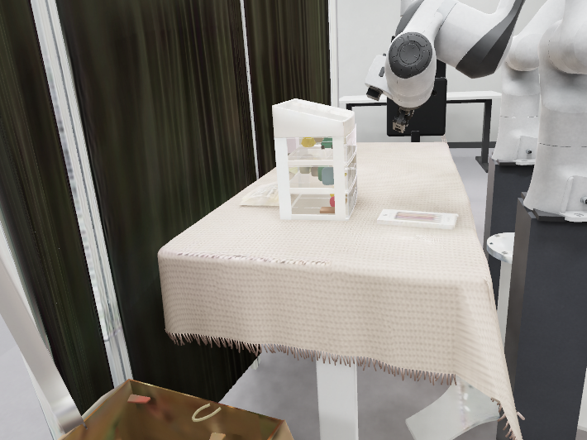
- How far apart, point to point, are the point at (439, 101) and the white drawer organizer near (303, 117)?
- 2.176 meters.
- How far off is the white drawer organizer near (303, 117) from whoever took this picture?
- 0.818 meters.
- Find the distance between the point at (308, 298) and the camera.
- 0.728 meters.
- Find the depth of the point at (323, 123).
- 0.813 meters.
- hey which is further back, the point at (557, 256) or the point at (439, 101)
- The point at (439, 101).
